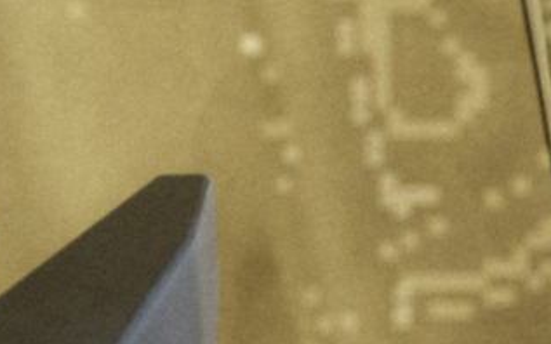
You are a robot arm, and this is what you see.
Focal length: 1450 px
[request] Work out how far the surface at (x=388, y=146) is from the camera's viewpoint. Answer in a sentence.
[reply] Along the camera's viewing axis, the surface at (x=388, y=146) is 115 mm out.
[request] Estimate how far from the lens the surface at (x=473, y=98) is. Answer in a sentence.
[reply] Seen from the camera, the surface at (x=473, y=98) lies at a depth of 106 mm.
[request] Looking at this photo, is the surface at (x=86, y=40) farther from the camera than the surface at (x=362, y=134)?
[reply] yes
[request] Estimate the camera's range to the surface at (x=92, y=115). Answer in a sentence.
[reply] From where the picture was taken, the surface at (x=92, y=115) is about 144 mm away.
[request] Of the surface at (x=254, y=13) and the surface at (x=53, y=79), which sits deeper in the scene? Answer in a sentence.
[reply] Given the surface at (x=254, y=13) and the surface at (x=53, y=79), the farther one from the lens is the surface at (x=53, y=79).
